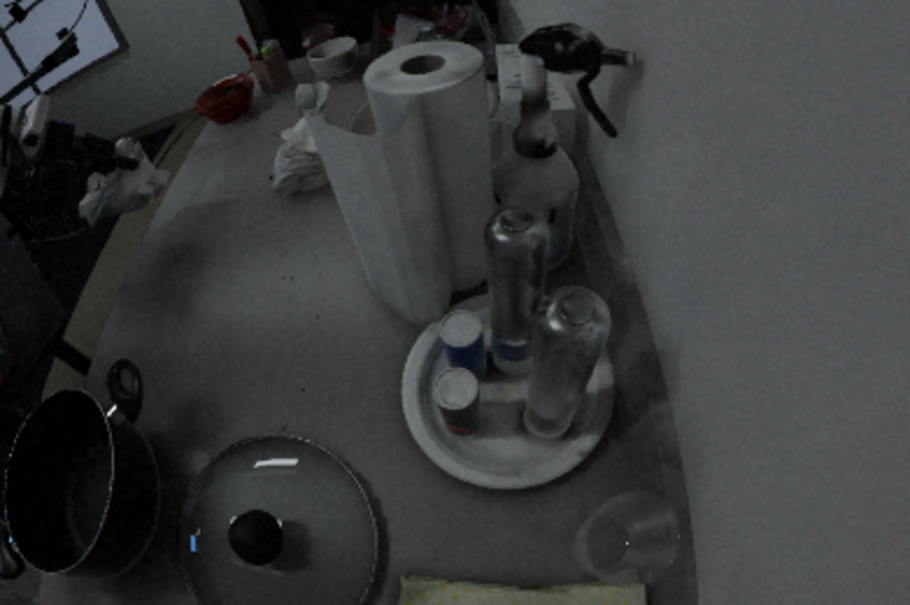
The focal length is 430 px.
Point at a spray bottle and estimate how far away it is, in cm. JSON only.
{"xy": [522, 166], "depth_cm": 43.5}
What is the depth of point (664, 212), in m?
0.304
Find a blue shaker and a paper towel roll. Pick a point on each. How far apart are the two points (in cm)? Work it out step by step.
Blue shaker: at (466, 329), depth ≈ 40.9 cm
Paper towel roll: at (427, 173), depth ≈ 37.5 cm
Difference in the image plane ≈ 14.6 cm
Depth difference = 40.9 - 37.5 = 3.4 cm
Distance = √(difference in the image plane² + depth difference²) = √(14.6² + 3.4²) = 15.0 cm
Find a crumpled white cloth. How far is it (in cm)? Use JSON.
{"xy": [126, 194], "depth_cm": 59.8}
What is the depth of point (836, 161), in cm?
11.0
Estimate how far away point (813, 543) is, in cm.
11.0
